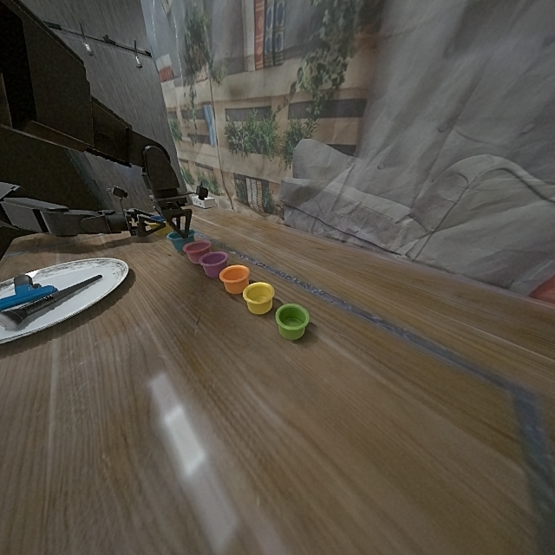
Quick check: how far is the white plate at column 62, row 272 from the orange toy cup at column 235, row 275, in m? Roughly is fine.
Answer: ~0.42 meters
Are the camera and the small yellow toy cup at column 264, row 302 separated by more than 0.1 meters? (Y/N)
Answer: Y
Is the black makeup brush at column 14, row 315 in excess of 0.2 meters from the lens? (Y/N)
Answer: Y
